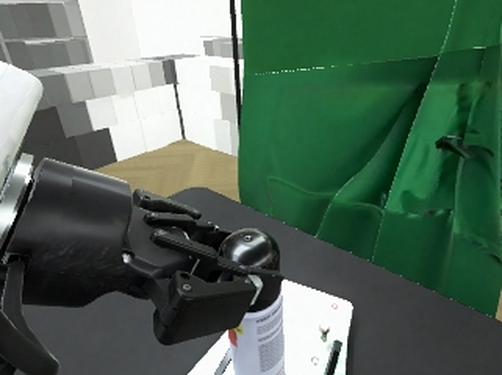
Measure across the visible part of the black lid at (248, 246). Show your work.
True size ≈ 4.6 cm
Endpoints: (224, 241), (279, 253)
Size in pixels = √((279 − 224)² + (253 − 241)²) = 56 px
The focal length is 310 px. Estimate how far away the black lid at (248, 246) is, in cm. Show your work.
Depth = focal length × true size ÷ size in pixels = 310 × 4.6 ÷ 56 = 25.5 cm
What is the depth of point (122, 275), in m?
0.162
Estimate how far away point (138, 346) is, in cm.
39.2
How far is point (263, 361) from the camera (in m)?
0.272
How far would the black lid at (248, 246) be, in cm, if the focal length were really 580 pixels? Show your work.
Depth = focal length × true size ÷ size in pixels = 580 × 4.6 ÷ 56 = 47.6 cm
